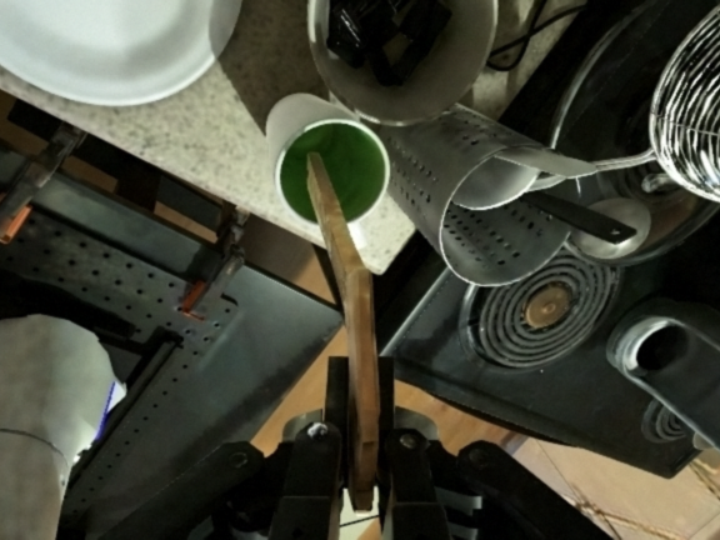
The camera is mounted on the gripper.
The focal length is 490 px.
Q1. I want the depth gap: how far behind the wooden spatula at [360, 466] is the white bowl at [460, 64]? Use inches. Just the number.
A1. 12.3

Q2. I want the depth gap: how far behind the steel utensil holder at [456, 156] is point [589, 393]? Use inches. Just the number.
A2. 14.9

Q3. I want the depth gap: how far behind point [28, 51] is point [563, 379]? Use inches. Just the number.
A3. 13.0

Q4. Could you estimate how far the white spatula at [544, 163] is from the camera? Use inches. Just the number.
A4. 12.9

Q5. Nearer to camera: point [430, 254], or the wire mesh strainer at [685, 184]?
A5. wire mesh strainer at [685, 184]

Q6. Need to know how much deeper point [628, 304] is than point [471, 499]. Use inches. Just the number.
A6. 21.7

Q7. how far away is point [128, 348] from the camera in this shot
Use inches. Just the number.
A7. 22.2

